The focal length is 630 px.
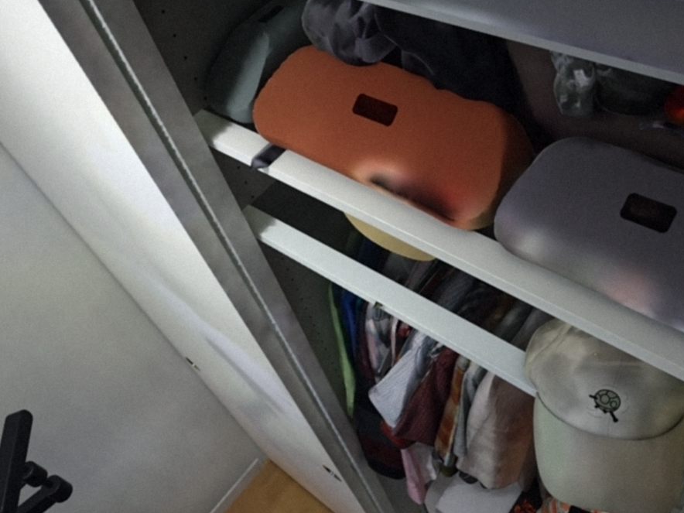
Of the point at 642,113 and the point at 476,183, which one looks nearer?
the point at 642,113

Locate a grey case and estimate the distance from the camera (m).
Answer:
(633, 210), 0.598 m

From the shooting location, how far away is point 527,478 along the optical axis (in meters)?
1.499

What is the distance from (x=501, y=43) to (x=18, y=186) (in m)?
1.188

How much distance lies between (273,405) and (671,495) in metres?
1.017

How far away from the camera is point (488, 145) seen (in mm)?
609

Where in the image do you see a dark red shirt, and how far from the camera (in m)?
(439, 380), 1.074 m

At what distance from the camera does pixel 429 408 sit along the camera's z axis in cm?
111.5

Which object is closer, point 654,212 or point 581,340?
point 654,212

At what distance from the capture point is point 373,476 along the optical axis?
1732 mm

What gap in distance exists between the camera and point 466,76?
613 mm

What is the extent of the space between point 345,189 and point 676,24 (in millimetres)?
530

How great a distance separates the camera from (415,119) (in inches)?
25.84

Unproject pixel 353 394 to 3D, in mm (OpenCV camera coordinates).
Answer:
(25, 302, 1387)

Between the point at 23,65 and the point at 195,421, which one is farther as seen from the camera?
the point at 195,421

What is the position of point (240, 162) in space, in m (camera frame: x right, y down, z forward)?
(-0.152, -0.140, 0.955)

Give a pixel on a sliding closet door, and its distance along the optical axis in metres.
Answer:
(22, 44), 0.738 metres

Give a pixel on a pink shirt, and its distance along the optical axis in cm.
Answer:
(414,478), 149.3 cm

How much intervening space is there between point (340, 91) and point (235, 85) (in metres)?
0.163

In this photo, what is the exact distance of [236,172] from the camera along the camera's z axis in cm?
95.7

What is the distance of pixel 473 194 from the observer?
2.002 feet
